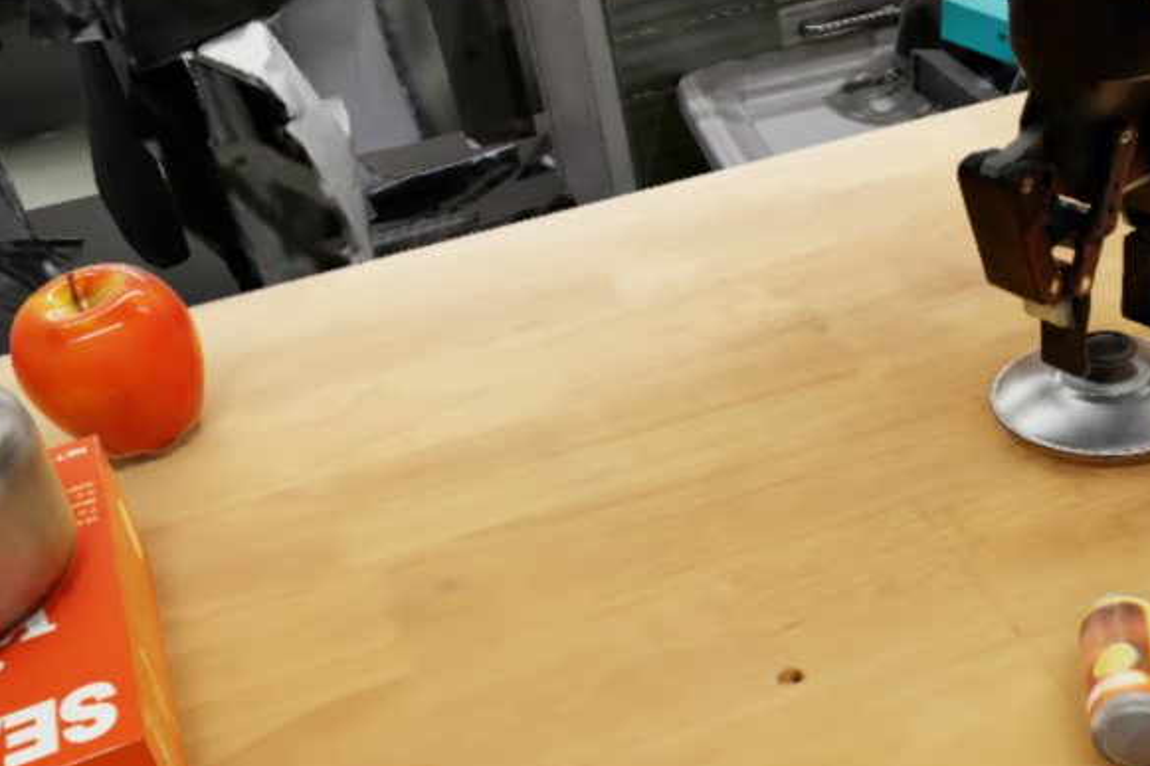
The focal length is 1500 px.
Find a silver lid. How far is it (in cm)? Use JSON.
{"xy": [1032, 404], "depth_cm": 61.7}
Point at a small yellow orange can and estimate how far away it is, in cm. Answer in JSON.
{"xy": [1129, 713], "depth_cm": 44.8}
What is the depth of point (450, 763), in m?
0.503
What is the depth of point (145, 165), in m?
2.230
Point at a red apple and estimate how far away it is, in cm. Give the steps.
Pixel: (101, 345)
Opposite edges: (41, 287), (185, 431)
Apparent size = sqrt((185 - 41)^2 + (431 - 287)^2) = 204 px
True size: about 8.8 cm
Depth = focal length * true size / apparent size = 1500 * 8.8 / 204 = 64.7 cm
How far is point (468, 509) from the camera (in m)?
0.629
